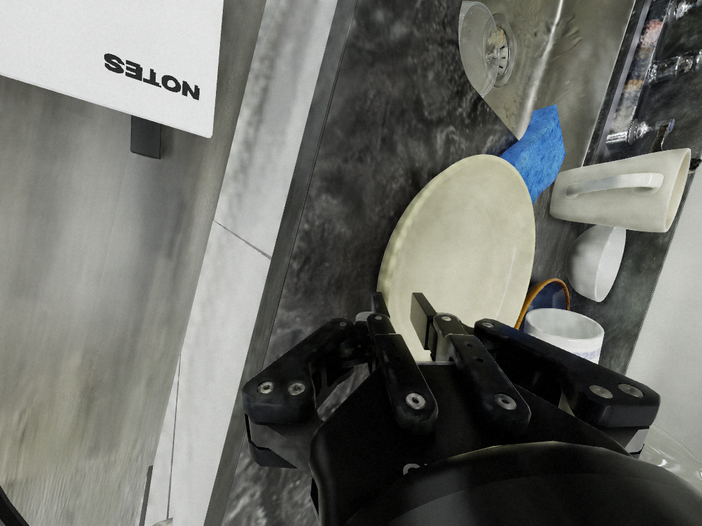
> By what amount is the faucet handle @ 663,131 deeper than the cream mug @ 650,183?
approx. 0.143 m
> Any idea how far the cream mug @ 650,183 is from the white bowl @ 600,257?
approx. 0.165 m
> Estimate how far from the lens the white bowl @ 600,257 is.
approx. 0.374 m
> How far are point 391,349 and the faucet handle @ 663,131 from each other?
approx. 0.623 m
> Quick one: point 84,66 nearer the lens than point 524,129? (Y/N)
Y
